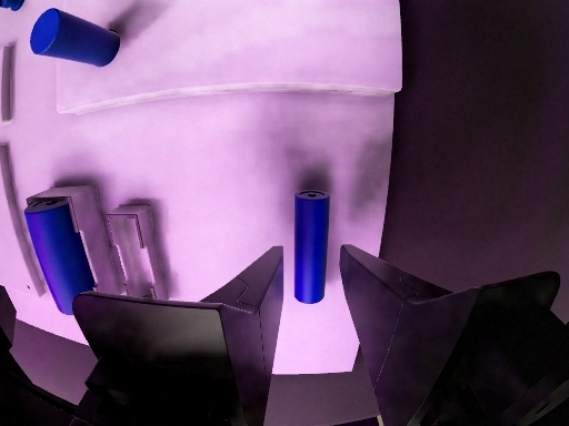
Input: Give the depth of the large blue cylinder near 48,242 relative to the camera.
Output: 88 millimetres
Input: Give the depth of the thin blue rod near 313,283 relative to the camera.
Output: 112 millimetres
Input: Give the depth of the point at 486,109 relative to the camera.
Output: 104 millimetres
